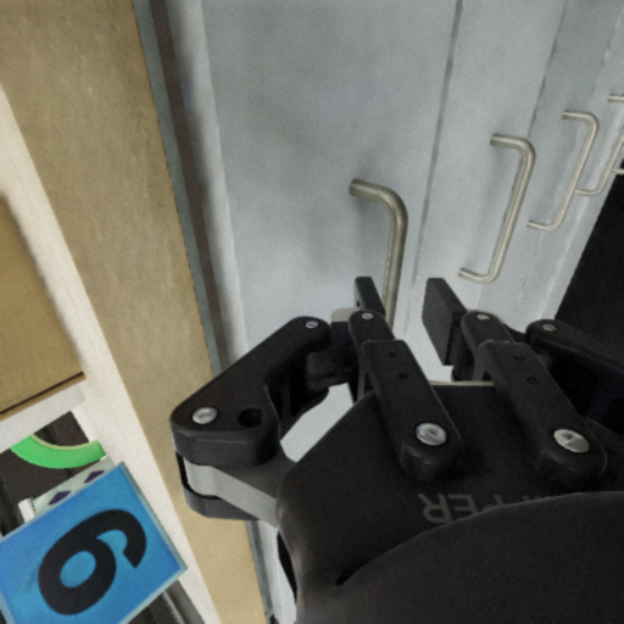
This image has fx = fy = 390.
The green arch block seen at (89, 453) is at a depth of 42.6 centimeters.
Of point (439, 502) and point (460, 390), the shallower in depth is point (439, 502).
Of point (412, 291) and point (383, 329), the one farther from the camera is point (412, 291).
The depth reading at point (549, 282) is 61.7 centimeters.
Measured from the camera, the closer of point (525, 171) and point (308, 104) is point (308, 104).
